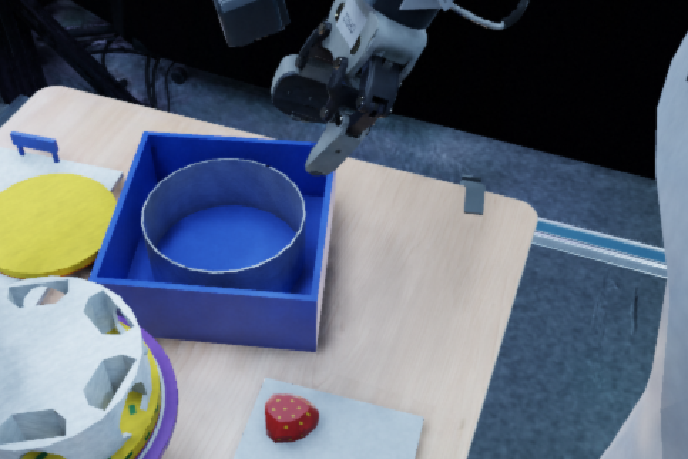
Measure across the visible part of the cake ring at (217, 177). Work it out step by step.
Real size: about 15.4 cm
Edges: (141, 215), (306, 229)
Apparent size = sqrt((306 - 141)^2 + (229 - 215)^2) = 166 px
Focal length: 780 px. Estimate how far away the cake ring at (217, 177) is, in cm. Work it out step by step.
Depth = focal length * real size / apparent size = 780 * 15.4 / 166 = 72.4 cm
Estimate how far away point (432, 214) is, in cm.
79.1
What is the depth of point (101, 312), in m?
0.564
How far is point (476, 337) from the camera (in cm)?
69.3
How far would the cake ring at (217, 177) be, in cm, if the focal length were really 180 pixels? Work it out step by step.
Depth = focal length * real size / apparent size = 180 * 15.4 / 166 = 16.7 cm
